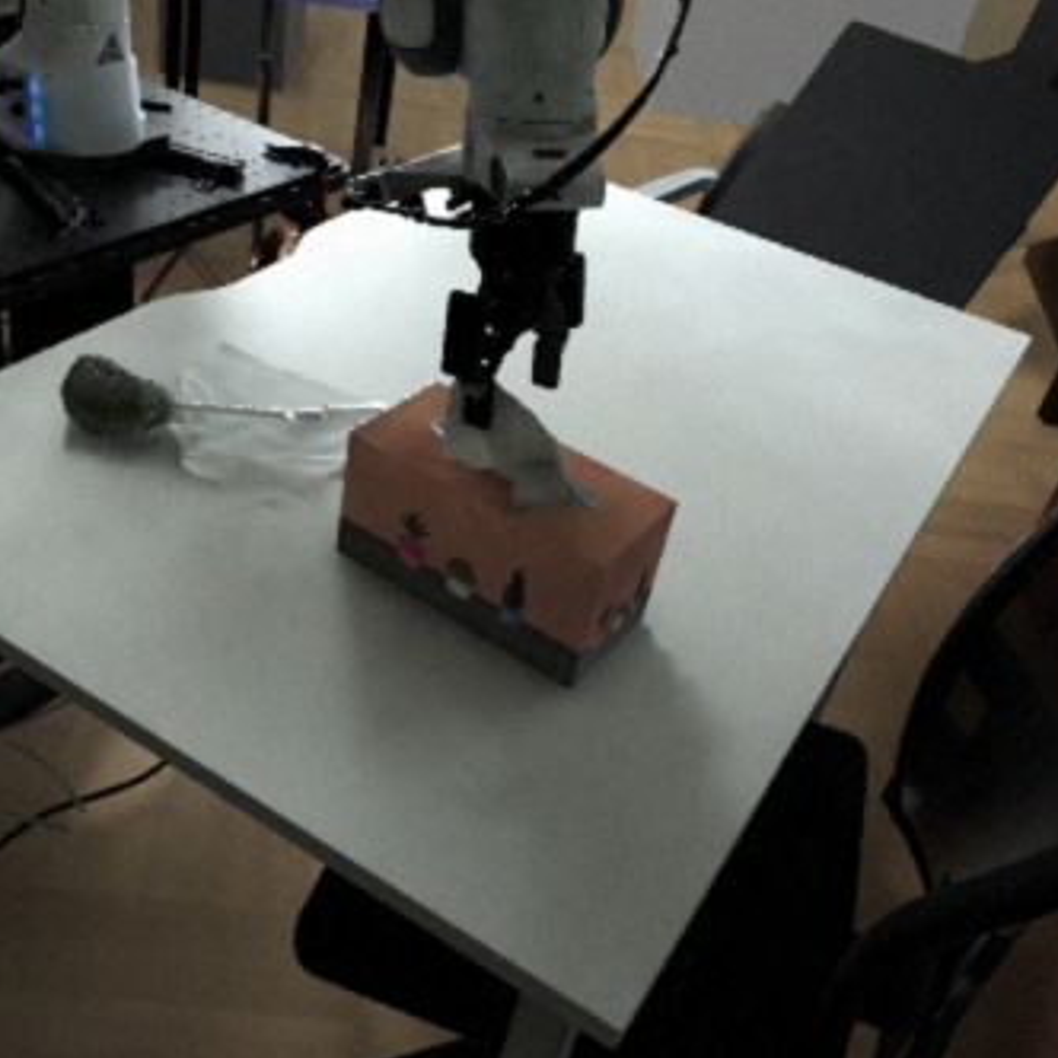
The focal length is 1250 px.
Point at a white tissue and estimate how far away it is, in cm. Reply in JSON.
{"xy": [530, 492], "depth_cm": 92.7}
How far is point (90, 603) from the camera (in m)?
0.958
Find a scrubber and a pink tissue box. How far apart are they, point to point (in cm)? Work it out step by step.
Scrubber: pixel (94, 393), depth: about 110.6 cm
Pink tissue box: pixel (460, 533), depth: about 95.2 cm
Difference across the image: about 34.6 cm
Depth difference = 110.6 - 95.2 = 15.4 cm
Straight-line distance = sqrt(difference across the image^2 + depth difference^2) = sqrt(34.6^2 + 15.4^2) = 37.9 cm
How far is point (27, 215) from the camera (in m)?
1.390
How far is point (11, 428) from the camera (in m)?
1.124
